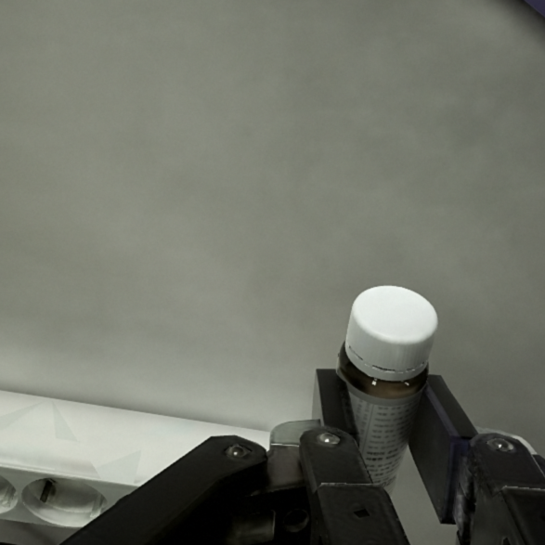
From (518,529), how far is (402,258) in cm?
16.0

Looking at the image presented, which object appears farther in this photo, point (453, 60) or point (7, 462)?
point (7, 462)

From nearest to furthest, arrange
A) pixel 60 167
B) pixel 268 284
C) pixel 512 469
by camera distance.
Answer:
1. pixel 512 469
2. pixel 60 167
3. pixel 268 284

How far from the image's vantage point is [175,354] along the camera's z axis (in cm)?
28.5

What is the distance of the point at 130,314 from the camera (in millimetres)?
271

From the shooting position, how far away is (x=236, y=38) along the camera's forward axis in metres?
0.198

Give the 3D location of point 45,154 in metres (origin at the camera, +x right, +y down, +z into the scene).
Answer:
(-0.082, -0.042, 0.225)

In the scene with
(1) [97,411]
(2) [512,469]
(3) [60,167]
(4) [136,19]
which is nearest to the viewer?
(2) [512,469]

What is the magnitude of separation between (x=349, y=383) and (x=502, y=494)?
0.058 meters

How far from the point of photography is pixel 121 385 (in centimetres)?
29.9

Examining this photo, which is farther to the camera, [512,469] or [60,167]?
[60,167]

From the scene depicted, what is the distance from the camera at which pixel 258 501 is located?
118 mm

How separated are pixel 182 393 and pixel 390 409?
163mm

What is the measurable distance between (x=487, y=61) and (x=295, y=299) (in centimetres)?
11.7

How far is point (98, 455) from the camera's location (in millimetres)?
286

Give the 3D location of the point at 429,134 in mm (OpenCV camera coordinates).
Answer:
(54, -48, 216)

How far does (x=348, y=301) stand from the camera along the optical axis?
0.861 ft

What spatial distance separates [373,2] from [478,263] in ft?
0.361

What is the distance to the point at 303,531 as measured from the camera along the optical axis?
4.84 inches

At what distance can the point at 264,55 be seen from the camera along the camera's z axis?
201 millimetres

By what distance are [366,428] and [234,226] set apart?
0.106 metres

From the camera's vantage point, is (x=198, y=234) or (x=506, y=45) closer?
(x=506, y=45)

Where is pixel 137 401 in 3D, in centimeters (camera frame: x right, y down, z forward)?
(-6.6, 6.3, 30.6)
